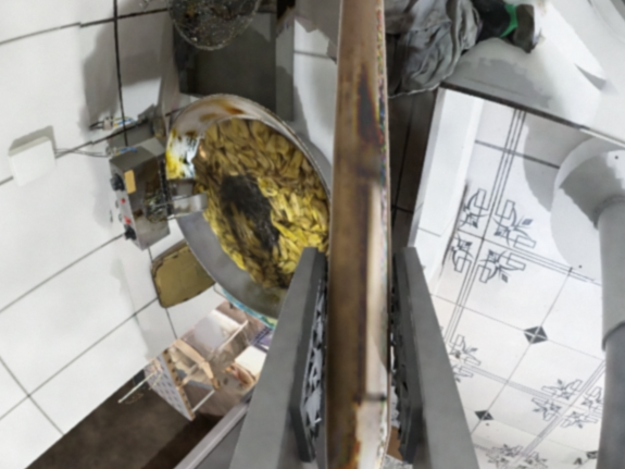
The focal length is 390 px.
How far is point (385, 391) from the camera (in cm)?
8.7
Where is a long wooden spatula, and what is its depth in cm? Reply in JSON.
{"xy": [359, 227], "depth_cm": 9.9}
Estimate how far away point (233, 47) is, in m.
0.946
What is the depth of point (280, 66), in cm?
84.9
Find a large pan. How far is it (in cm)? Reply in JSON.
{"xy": [191, 130], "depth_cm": 89.1}
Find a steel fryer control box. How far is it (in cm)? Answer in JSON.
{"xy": [128, 169], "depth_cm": 83.4}
